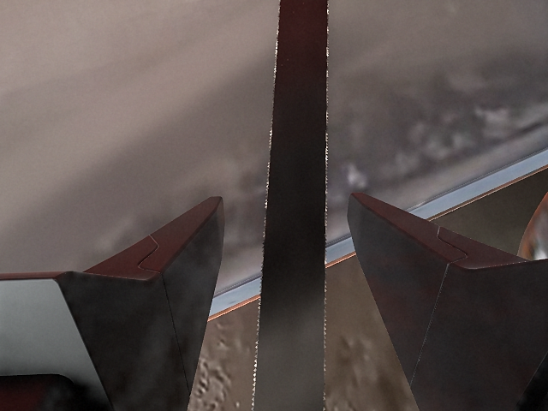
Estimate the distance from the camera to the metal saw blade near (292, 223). 11.7 centimetres
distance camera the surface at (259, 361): 10.4 centimetres
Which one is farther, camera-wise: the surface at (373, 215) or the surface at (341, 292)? the surface at (341, 292)
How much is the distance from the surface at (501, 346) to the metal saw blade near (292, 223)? 7.6 centimetres
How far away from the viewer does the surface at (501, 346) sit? 4.8 centimetres
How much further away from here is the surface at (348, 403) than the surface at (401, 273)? 19.4 centimetres
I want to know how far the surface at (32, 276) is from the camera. 3.3 centimetres
